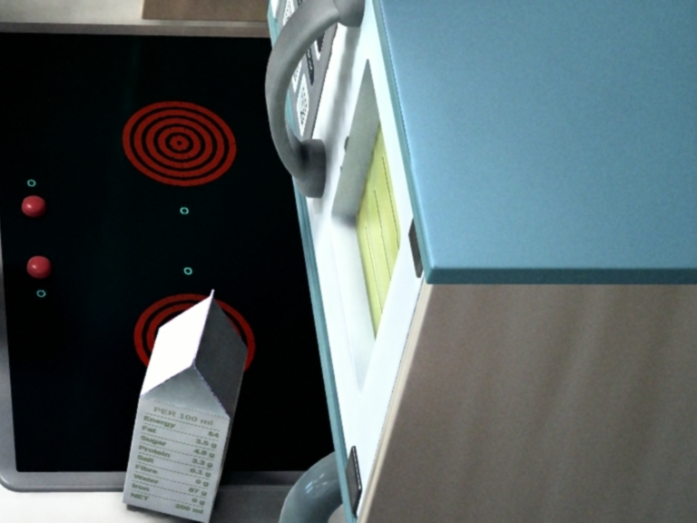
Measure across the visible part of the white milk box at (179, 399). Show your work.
True size ≈ 3.8 cm
Endpoints: (140, 391), (234, 411)
Apparent size = sqrt((234 - 140)^2 + (411 - 391)^2) = 96 px
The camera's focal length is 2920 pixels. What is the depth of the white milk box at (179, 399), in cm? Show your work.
Depth = focal length * true size / apparent size = 2920 * 3.8 / 96 = 115.6 cm
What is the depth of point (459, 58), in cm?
84.9
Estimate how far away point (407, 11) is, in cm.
86.0
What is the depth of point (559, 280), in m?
0.804
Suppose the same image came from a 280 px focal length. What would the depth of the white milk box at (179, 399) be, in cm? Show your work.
Depth = focal length * true size / apparent size = 280 * 3.8 / 96 = 11.1 cm
